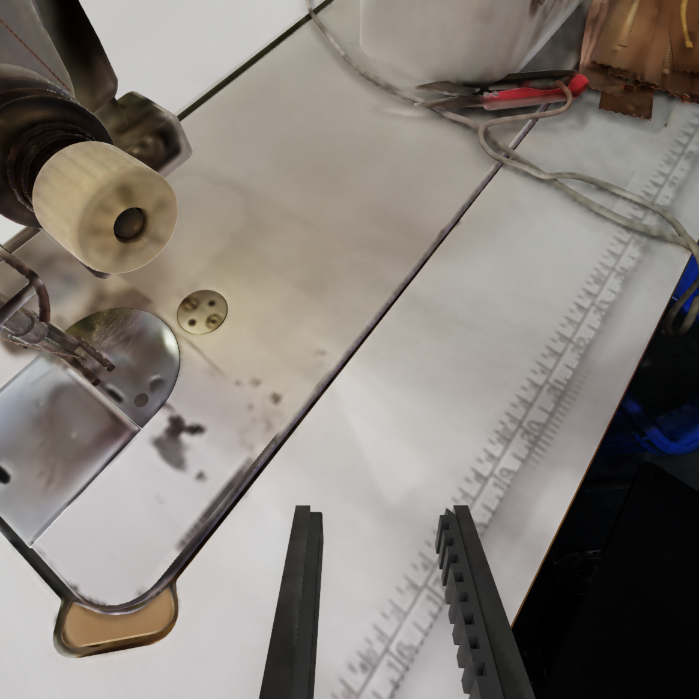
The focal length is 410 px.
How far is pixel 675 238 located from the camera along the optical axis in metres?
0.21

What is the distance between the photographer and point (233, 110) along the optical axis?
9.96 inches

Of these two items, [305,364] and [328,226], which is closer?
[305,364]

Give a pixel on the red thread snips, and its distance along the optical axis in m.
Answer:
[534,89], 0.246 m

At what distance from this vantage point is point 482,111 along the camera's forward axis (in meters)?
0.25

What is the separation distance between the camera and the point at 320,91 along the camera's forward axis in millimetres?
259

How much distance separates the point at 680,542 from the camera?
552mm

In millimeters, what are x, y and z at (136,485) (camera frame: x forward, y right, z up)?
(170, -88, -56)

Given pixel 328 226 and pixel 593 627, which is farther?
pixel 593 627

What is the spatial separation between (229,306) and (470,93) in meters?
0.20

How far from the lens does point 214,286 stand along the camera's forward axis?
20.5 cm

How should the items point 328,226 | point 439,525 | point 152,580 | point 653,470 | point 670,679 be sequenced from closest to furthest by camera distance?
point 439,525 < point 152,580 < point 328,226 < point 670,679 < point 653,470

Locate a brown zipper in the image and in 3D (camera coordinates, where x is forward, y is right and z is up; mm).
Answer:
[625,34], at (261, 182, 209)

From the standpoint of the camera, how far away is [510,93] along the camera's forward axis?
0.798 ft

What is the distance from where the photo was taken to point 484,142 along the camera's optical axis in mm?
229

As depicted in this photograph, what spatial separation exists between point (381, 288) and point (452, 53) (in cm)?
15.4

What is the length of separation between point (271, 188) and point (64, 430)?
0.520 feet

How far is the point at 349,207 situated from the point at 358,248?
28 mm

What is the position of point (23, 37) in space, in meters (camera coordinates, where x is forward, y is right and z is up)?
(0.069, -0.057, 0.054)

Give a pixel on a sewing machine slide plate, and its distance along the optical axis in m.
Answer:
(74, 439), 0.177 m
